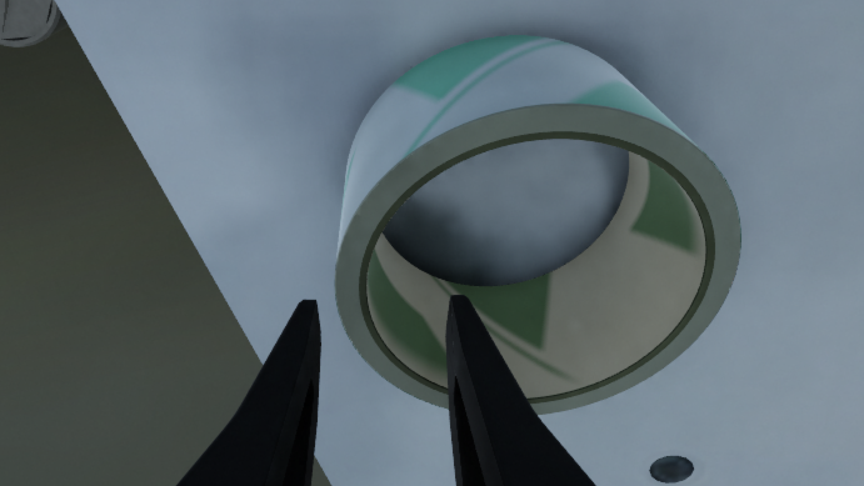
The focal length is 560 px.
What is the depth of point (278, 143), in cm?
16.1
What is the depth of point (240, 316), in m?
0.197
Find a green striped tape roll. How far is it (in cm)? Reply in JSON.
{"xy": [670, 195], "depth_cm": 13.6}
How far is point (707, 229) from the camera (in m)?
0.120
